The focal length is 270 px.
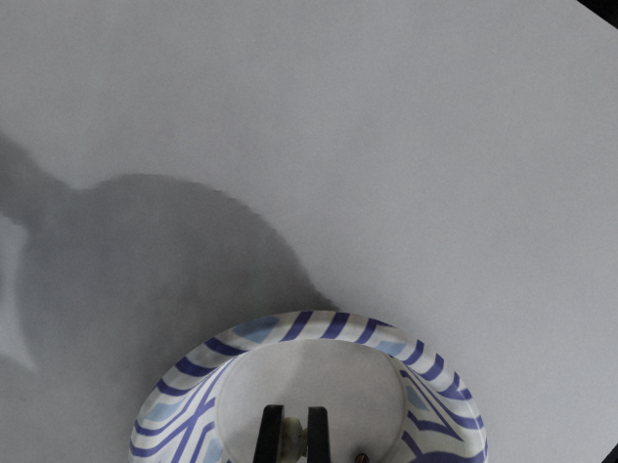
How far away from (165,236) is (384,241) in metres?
0.107

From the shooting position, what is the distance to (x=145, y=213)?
5.11 inches

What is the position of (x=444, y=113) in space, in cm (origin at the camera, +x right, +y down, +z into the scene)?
(6.2, -5.4, 12.5)

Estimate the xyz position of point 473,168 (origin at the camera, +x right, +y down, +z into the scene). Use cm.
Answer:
(7.8, -3.0, 12.9)

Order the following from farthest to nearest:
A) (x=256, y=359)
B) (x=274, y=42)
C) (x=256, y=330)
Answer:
(x=256, y=359) → (x=274, y=42) → (x=256, y=330)

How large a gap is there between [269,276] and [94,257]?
3.37 inches

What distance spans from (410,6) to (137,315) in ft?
0.630

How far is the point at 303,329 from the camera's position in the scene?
0.322 ft

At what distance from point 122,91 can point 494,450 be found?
10.50 inches

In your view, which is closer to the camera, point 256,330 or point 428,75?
point 256,330

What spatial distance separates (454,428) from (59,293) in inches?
7.61

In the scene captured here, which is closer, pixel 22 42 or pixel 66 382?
pixel 22 42

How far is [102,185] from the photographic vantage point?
12.7 cm

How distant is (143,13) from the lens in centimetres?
11.6

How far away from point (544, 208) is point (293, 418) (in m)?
0.148

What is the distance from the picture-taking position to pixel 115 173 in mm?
127

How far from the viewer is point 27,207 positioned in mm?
128

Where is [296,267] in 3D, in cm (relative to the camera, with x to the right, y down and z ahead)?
(-0.6, 1.8, 13.5)

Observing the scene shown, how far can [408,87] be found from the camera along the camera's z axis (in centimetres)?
12.3

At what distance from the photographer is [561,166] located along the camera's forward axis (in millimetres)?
129

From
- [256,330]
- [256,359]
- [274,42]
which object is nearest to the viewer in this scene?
[256,330]

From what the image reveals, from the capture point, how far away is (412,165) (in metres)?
0.128

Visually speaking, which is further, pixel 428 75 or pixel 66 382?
pixel 66 382
